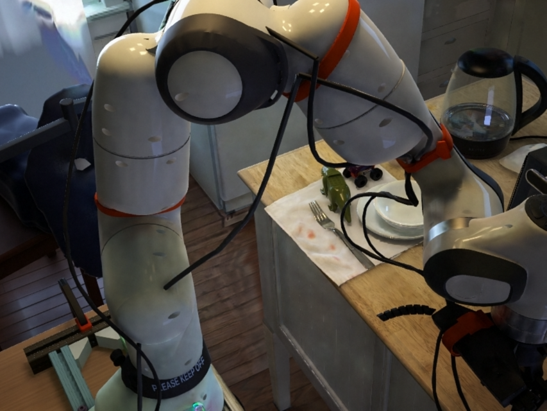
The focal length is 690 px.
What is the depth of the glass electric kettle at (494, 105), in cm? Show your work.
Actual size ≈ 22.0 cm
Edge pixels: (483, 155), (507, 52)
Size in the image = √((507 − 483)² + (155 − 52)²) = 106 px
Distance from the camera = focal length × actual size ÷ size in the image = 690 × 22.0 ÷ 106 = 143.2 cm
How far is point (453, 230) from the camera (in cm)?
79.9
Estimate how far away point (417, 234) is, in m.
1.336
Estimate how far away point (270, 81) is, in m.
0.631
